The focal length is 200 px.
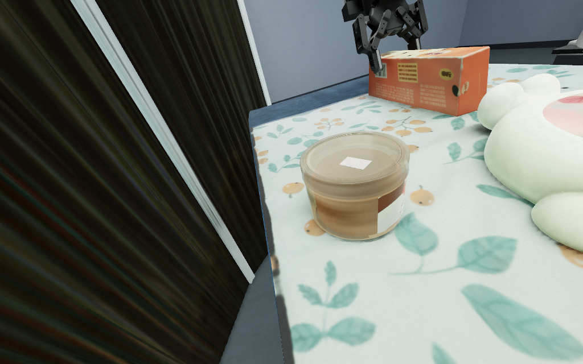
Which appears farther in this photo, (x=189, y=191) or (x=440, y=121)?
(x=189, y=191)

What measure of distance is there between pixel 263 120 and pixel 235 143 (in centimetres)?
28.2

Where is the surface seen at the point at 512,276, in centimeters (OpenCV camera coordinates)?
(13.8, 5.9, 12.6)

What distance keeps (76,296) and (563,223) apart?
2.113ft

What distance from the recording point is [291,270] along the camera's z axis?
0.161 metres

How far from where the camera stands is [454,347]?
106mm

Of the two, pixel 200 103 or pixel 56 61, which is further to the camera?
pixel 200 103

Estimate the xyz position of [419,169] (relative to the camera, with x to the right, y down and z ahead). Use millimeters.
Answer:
(144, -14, 225)

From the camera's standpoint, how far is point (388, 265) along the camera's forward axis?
0.486ft

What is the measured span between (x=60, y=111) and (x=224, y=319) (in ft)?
2.548

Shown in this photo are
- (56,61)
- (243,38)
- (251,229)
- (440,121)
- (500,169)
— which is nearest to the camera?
(500,169)

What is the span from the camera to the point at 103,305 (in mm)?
407

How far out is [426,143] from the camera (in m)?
0.267

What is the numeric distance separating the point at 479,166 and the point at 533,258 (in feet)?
0.356

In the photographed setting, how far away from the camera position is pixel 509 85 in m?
0.225

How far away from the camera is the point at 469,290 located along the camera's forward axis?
125 millimetres

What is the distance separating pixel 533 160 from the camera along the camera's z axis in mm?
156

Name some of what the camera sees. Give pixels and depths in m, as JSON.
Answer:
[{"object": "long orange food box", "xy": [461, 93], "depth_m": 0.288}, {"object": "jar", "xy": [381, 210], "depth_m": 0.147}]
